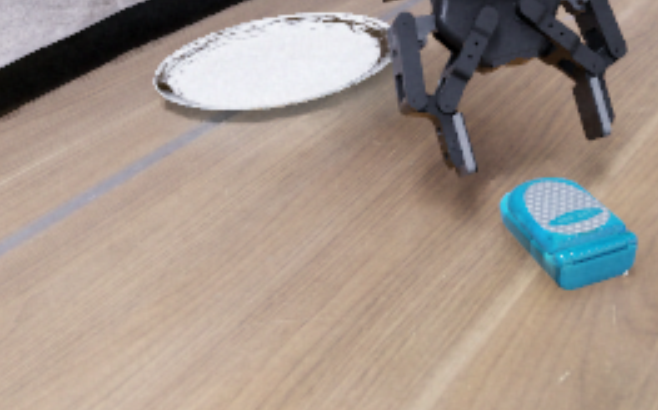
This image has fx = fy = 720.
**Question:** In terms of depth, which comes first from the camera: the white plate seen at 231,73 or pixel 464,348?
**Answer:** Pixel 464,348

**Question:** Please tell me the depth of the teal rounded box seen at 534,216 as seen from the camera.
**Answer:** 428 millimeters

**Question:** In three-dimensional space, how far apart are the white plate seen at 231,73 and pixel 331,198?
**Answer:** 295 millimeters

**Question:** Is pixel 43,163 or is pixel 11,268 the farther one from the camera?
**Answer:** Pixel 43,163

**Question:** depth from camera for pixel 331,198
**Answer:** 537 millimeters

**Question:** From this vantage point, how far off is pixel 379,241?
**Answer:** 482 millimeters

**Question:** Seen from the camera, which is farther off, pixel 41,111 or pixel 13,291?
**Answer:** Pixel 41,111

